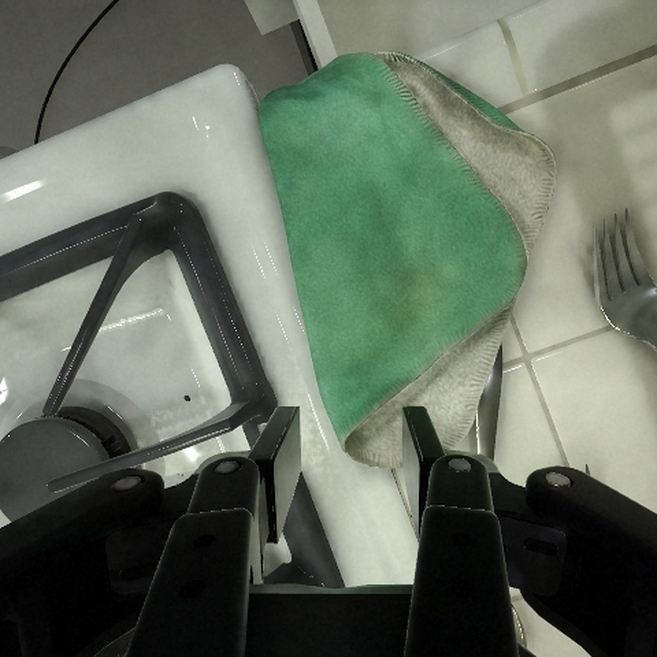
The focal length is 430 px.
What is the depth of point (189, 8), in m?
1.116
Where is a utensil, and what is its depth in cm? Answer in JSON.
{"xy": [487, 411], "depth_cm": 20.0}
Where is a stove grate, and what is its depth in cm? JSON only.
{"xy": [162, 212], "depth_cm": 20.2}
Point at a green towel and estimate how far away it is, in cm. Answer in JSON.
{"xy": [468, 200], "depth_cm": 19.5}
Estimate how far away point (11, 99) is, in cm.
116.1
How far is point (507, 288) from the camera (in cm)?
19.4
